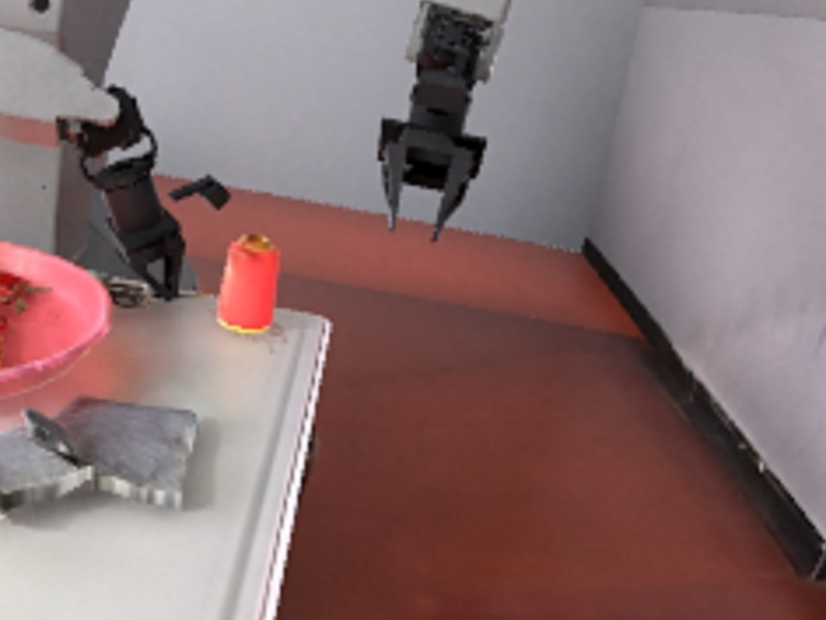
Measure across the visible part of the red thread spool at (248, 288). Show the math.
True span ≈ 10.8 cm
Endpoints: (241, 332), (257, 235)
Span in pixels = √((257 − 241)² + (332 − 235)²) = 98 px
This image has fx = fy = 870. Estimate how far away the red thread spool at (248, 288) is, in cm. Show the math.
Distance from the camera = focal length × true span / span in pixels = 870 × 10.8 / 98 = 95.9 cm
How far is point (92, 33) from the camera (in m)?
1.114
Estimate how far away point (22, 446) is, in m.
0.603
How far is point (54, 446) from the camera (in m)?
0.623
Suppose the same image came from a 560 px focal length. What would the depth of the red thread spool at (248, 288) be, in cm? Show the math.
Distance from the camera = focal length × true span / span in pixels = 560 × 10.8 / 98 = 61.7 cm
